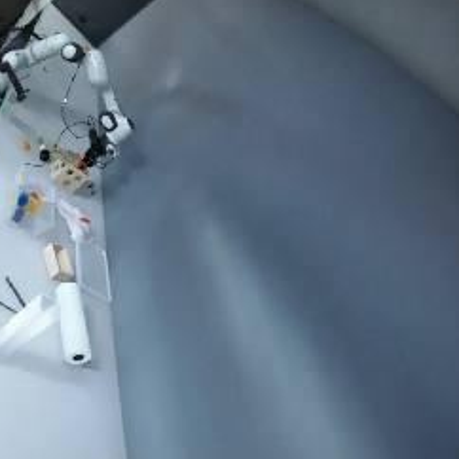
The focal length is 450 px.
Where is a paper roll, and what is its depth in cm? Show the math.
Pixel: (67, 310)
Opposite edges: (65, 282), (79, 364)
Apparent size = sqrt((79 - 65)^2 + (364 - 282)^2) = 83 px
Actual size: about 32.4 cm
Distance from the camera = focal length * actual size / apparent size = 450 * 32.4 / 83 = 175.7 cm
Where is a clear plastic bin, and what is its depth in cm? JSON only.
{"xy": [29, 226], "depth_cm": 176.7}
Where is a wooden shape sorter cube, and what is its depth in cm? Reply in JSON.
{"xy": [80, 175], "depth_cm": 222.7}
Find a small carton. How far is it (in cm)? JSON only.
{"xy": [54, 262], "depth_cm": 178.7}
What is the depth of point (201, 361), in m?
1.552
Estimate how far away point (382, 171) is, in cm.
139.9
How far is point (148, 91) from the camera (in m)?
2.924
